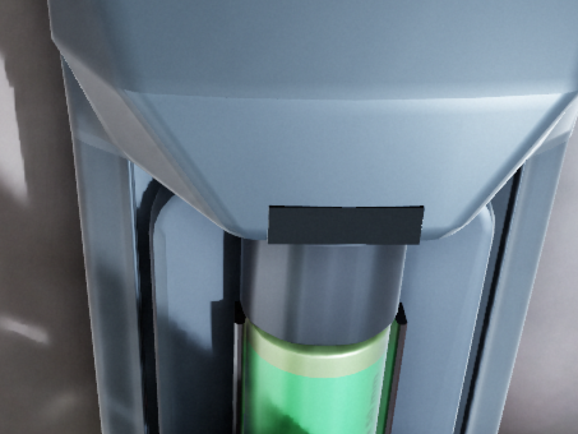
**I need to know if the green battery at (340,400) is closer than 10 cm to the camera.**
yes

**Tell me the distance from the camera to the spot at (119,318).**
9.5 cm

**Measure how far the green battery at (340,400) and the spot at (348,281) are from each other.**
1.3 cm

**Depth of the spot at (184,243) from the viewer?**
8.5 cm

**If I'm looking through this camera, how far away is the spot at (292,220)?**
7.0 cm

